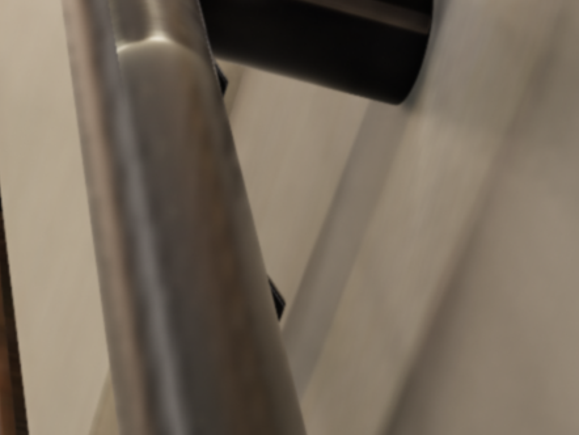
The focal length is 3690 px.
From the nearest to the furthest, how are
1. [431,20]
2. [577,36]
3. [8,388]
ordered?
[577,36], [431,20], [8,388]

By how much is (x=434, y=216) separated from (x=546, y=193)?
0.116 feet

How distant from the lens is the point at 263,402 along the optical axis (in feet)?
0.86

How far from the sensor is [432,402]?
335mm

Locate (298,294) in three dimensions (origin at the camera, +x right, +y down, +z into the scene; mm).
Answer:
(1, 8, 397)

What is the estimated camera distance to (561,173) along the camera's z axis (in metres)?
0.31

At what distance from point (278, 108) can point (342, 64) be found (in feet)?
0.21

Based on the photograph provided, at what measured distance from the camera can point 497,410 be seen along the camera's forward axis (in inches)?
12.40

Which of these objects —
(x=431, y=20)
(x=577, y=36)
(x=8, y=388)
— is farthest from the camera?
(x=8, y=388)

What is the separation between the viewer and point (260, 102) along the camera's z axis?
17.28 inches

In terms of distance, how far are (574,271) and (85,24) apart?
5.9 centimetres

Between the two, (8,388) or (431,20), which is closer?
(431,20)

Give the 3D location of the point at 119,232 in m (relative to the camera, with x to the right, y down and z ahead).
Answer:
(-0.013, 0.001, 0.293)

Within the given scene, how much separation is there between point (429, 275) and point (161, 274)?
0.07 metres

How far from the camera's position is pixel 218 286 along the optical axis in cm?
27.8

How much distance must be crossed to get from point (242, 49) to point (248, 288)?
0.09 metres

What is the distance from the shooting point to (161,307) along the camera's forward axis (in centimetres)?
27.6

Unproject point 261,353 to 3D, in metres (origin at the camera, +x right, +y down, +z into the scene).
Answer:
(-0.002, 0.010, 0.270)

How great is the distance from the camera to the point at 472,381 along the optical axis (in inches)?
12.77

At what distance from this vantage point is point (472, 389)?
32.4cm

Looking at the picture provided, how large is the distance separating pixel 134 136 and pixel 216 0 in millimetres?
55

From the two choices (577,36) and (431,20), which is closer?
(577,36)
